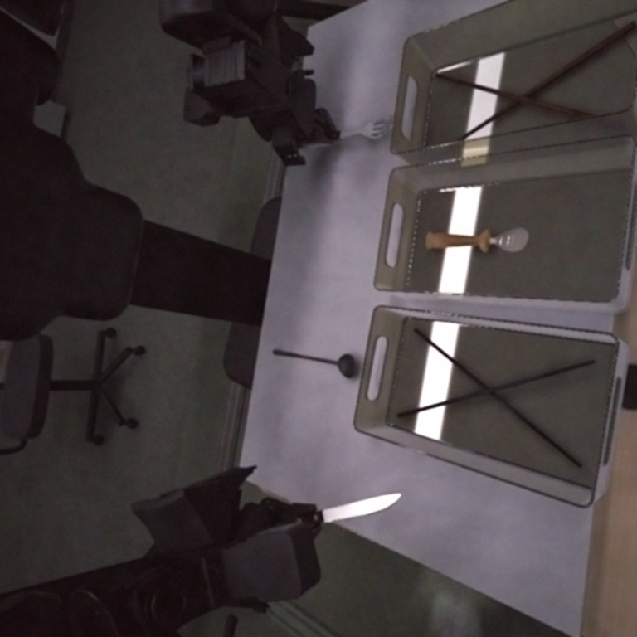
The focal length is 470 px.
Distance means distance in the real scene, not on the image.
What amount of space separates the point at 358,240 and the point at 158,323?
1.776 m

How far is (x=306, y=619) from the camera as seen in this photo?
139.3 cm

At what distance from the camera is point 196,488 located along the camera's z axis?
1.339ft

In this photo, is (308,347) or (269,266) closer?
(308,347)

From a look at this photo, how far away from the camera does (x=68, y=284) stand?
63.0 cm

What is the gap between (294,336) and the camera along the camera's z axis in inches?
29.75

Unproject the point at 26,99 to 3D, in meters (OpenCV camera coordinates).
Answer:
(-0.368, -0.275, 0.590)

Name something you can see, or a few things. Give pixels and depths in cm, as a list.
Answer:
- brown wooden chopstick (577, 114): 51.2 cm
- knife (343, 514): 52.7 cm
- smoky clear basket (585, 430): 47.5 cm
- fork (368, 131): 68.8 cm

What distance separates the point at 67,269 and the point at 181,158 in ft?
6.311

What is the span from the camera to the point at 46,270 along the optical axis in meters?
0.597

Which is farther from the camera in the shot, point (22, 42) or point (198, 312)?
point (198, 312)

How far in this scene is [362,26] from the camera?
75.1cm

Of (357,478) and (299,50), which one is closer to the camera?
(299,50)

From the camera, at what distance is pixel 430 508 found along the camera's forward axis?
572mm

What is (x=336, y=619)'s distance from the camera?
1.350 meters

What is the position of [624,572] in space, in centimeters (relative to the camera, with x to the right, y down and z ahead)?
(29.9, 24.9, 45.8)

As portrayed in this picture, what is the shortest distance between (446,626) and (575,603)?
2.721 feet

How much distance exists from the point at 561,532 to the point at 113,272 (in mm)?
647
